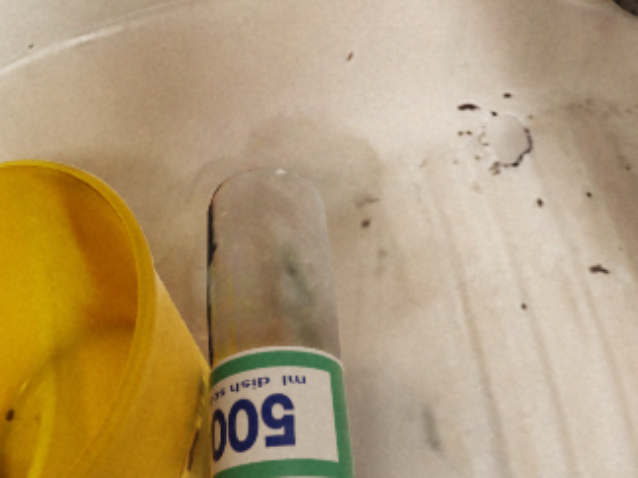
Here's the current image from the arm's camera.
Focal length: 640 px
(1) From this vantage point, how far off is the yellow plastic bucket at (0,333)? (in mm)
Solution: 285 mm.
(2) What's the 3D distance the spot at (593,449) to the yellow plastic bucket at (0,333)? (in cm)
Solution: 27.3 cm.
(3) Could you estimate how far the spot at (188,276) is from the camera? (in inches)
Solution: 12.7 in.
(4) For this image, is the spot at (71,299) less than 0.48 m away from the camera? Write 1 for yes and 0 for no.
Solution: 1
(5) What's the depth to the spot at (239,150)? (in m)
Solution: 0.355 m.
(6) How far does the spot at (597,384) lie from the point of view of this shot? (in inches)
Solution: 9.5 in.
